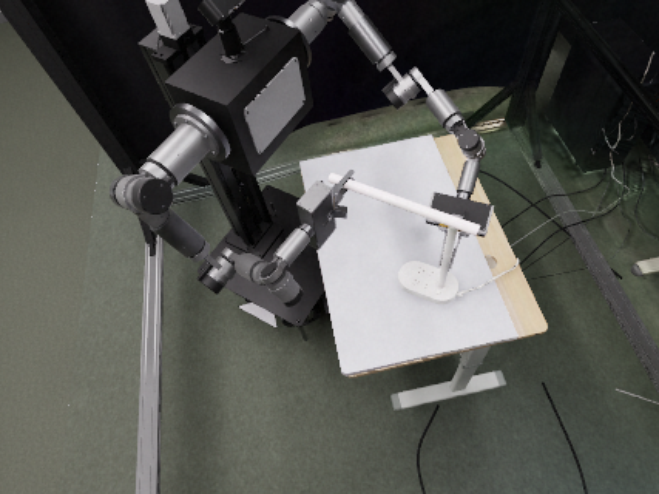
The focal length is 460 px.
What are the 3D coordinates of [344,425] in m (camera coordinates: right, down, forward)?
(0.062, 0.695, 1.775)

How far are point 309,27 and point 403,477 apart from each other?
60.12 inches

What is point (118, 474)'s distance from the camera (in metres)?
1.77

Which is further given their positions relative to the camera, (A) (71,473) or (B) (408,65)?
(B) (408,65)

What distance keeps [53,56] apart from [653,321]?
2555 millimetres

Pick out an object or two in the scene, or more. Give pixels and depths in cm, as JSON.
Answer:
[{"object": "white desk lamp", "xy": [440, 292], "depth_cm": 129.7}]

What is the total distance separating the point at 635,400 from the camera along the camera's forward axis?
1705mm

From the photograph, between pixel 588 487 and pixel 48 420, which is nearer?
pixel 588 487

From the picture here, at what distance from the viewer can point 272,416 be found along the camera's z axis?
71.81 inches

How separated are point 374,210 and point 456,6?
1.03 metres

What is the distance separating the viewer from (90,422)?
1.89 m

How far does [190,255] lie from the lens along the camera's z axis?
1124mm

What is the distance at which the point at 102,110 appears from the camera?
1.95 meters

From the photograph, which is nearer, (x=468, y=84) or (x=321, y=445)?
(x=321, y=445)

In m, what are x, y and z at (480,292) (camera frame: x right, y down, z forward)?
(0.443, 0.133, 1.320)

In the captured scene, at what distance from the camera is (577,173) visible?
228.7cm

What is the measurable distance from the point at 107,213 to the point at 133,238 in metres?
0.25

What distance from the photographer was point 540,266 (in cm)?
204.0
